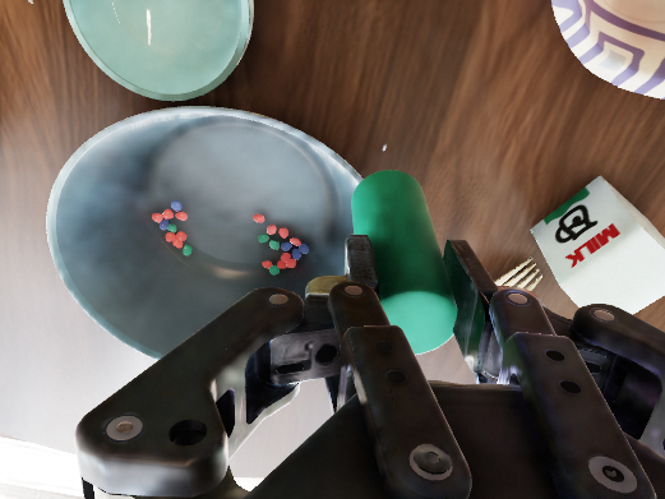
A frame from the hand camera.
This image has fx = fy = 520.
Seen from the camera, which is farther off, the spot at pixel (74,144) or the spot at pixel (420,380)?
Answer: spot at pixel (74,144)
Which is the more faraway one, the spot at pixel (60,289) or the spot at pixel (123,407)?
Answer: spot at pixel (60,289)
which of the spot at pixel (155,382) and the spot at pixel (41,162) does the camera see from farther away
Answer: spot at pixel (41,162)
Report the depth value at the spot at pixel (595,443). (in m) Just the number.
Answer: 0.08
